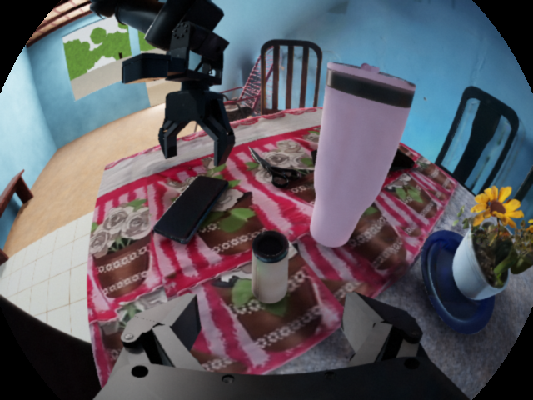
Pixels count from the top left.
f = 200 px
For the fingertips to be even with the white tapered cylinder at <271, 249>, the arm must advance 2.8 inches.
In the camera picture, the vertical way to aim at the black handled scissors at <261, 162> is up.
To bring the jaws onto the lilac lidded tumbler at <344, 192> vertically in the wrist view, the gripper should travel 3.1 inches up.
